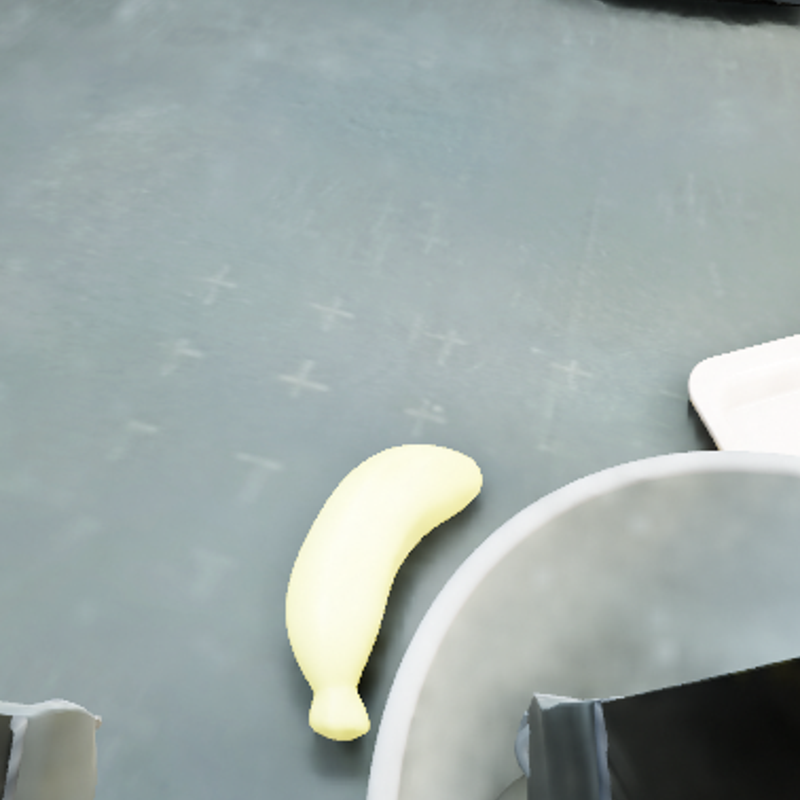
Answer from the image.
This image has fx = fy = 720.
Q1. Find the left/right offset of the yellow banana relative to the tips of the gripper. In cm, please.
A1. right 0.5 cm

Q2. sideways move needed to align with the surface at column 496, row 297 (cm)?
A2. right 6.7 cm

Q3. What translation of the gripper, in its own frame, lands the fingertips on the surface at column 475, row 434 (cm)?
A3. right 5.1 cm, then up 4.4 cm, then forward 15.9 cm

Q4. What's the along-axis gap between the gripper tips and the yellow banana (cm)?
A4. 9.6 cm

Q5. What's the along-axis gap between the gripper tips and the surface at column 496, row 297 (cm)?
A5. 20.1 cm

